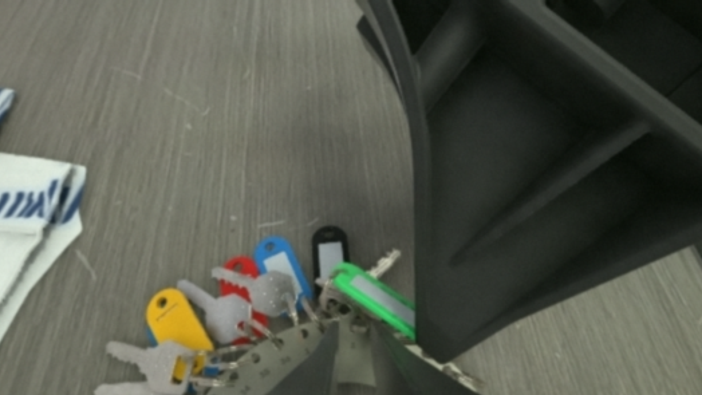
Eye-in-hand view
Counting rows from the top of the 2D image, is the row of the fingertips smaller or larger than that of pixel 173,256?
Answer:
larger
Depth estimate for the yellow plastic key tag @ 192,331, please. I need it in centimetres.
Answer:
14.1 centimeters
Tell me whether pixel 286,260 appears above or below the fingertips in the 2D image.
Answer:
above
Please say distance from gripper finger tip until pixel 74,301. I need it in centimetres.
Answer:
16.0 centimeters
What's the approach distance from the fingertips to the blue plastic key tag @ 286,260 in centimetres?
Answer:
5.0 centimeters
